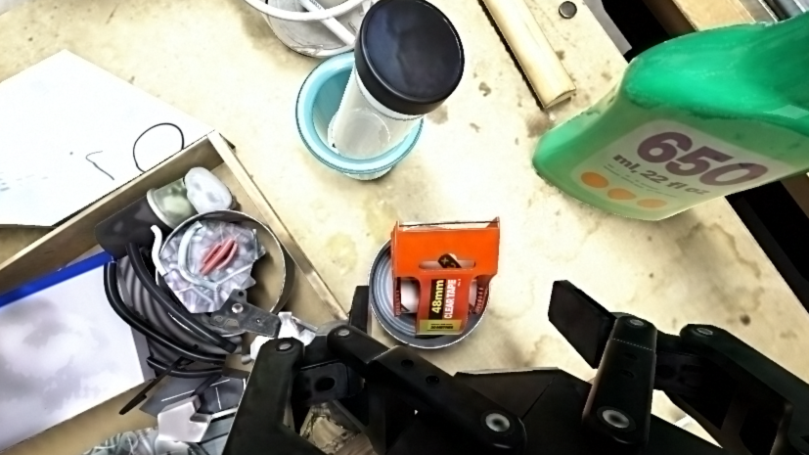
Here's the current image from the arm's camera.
How far forward until the jaws are level with the white rectangular packet at (x=72, y=331) in m? Tell me briefly.
Answer:
Roughly 0.04 m.
Looking down the gripper's axis, how far ahead of the tips is the hammer at (x=550, y=77) in m? Tell me briefly.
Answer:
Around 0.14 m forward.
In the wrist camera's image, what's the vertical gap between the surface at (x=561, y=38) and the gripper's pointing direction in m? Tell me briefly.
Answer:
You need 0.15 m up.
Distance the end effector must still advance to draw even with the green spray bottle at (x=643, y=130) in m? Tell me briefly.
Answer:
0.04 m ahead.
Find the offset of the white leaflet at (x=78, y=113) from the fingertip point, expressed in the gripper frame. In m, please. Reply in plain English.
Answer:
0.26 m left, 0.09 m up and 0.12 m forward, relative to the hand.
